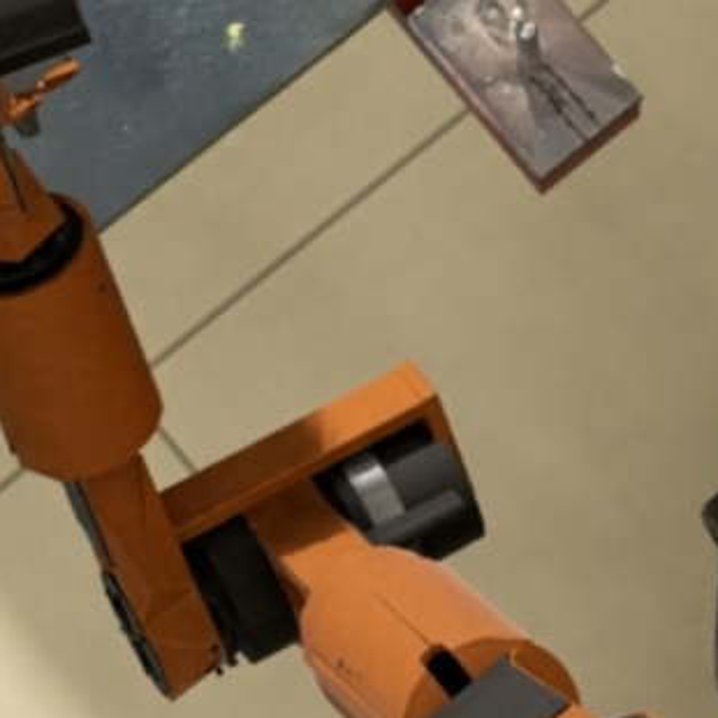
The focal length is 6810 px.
**Judging by depth only, is the metal plate located at 533,100 nearer to the viewer than point 360,702? True or false?**
False

**Looking at this photo, what's the depth of point 262,612?**
~257cm

**Estimate how far the metal plate located at 533,100 lies from point 209,61 in the physical scene.**
~14cm

